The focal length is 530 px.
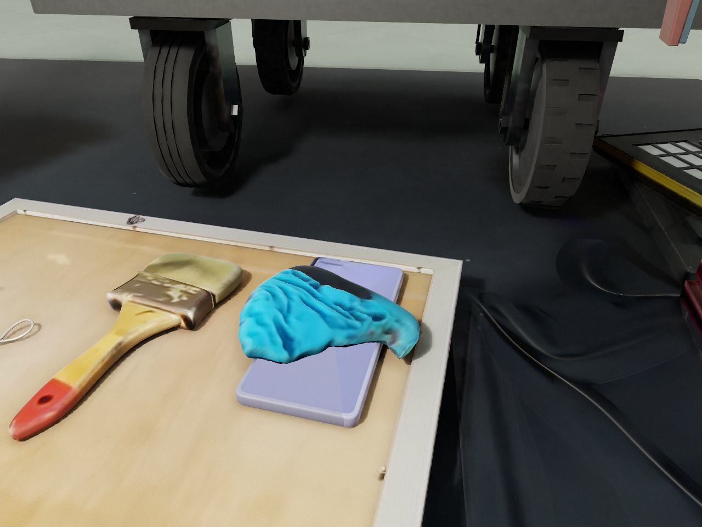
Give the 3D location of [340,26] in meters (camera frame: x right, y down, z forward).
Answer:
(-0.032, -0.710, 1.577)

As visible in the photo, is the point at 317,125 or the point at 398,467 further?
the point at 317,125

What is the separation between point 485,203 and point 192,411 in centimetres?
41.1

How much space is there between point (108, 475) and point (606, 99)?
38.29 inches

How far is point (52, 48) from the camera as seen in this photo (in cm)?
130.7

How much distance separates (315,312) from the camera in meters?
0.329

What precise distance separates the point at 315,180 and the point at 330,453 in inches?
16.73

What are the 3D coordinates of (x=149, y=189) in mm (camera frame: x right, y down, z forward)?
(-238, -88, 623)

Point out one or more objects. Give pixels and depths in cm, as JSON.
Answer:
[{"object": "blue rag", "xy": [276, 314], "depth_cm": 32.3}, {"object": "phone", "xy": [300, 391], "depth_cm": 29.5}, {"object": "paint brush", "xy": [170, 285], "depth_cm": 36.7}]

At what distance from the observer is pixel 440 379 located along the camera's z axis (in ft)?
1.017

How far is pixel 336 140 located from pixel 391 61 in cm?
52.8

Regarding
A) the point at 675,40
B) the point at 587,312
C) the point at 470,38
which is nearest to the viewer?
the point at 675,40

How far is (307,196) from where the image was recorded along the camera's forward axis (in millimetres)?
608

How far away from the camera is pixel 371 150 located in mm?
729

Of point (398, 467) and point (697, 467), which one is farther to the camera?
point (697, 467)

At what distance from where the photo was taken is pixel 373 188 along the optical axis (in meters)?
0.625

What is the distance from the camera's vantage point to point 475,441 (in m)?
0.321

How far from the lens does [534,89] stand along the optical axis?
51.2 cm
